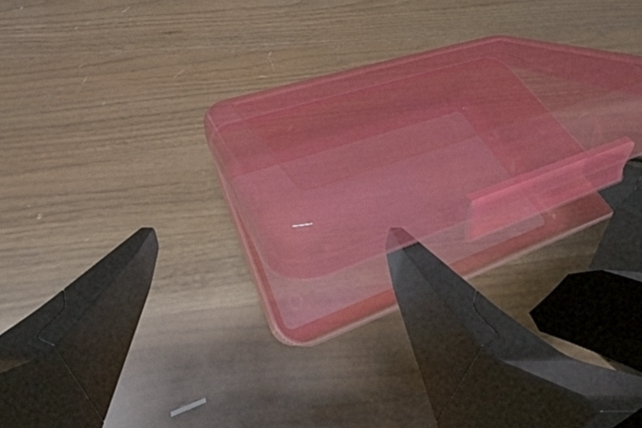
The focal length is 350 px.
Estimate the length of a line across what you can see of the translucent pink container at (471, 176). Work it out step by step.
True size ~ 13.4 cm
Endpoints: (427, 51), (502, 264)
Size in pixels = sqrt((502 - 427)**2 + (264 - 51)**2) = 226 px
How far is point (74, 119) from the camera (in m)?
0.240
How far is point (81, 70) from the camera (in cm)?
26.1
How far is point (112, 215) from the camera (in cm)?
21.0
